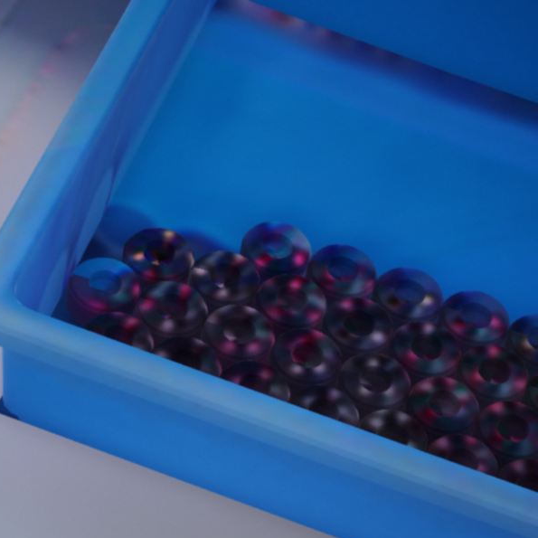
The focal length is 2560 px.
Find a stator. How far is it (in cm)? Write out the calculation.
Location: (110, 285)
Edges: (66, 296), (139, 282)
Size in the image = √((139 − 66)² + (296 − 282)²) = 74 px
True size ≈ 3.6 cm
Distance from the camera = focal length × true size ÷ size in the image = 2560 × 3.6 ÷ 74 = 124.5 cm
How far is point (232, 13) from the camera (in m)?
1.392
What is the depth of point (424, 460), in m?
1.108
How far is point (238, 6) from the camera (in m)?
1.396
